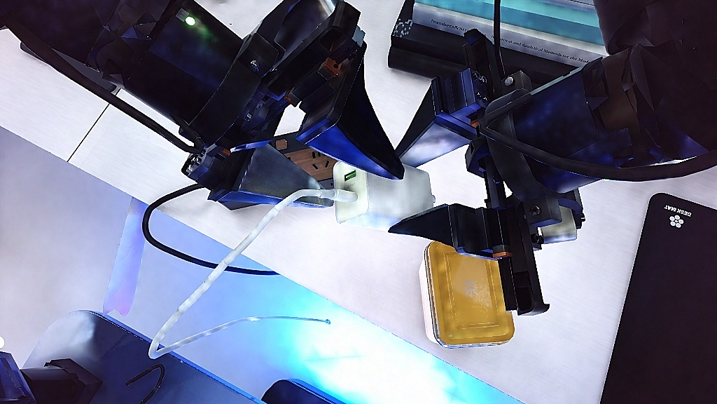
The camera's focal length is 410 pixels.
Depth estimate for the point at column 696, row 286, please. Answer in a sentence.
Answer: The camera depth at the point at column 696, row 286 is 41.8 cm.
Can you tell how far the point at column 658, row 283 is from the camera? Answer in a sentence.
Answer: Measured from the camera, the point at column 658, row 283 is 42.2 cm away.
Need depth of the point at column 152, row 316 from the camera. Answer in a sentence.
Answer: From the look of it, the point at column 152, row 316 is 122.4 cm from the camera.
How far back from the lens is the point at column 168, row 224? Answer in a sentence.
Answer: The point at column 168, row 224 appears at a camera distance of 130.8 cm.
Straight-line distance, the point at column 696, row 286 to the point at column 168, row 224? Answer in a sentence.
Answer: The vector from the point at column 696, row 286 to the point at column 168, row 224 has a length of 130.6 cm.
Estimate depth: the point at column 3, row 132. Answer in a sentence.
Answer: The point at column 3, row 132 sits 147.5 cm from the camera.
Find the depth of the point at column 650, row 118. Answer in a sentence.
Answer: The estimated depth of the point at column 650, row 118 from the camera is 16.2 cm.
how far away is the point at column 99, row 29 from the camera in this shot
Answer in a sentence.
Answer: The point at column 99, row 29 appears at a camera distance of 17.1 cm.
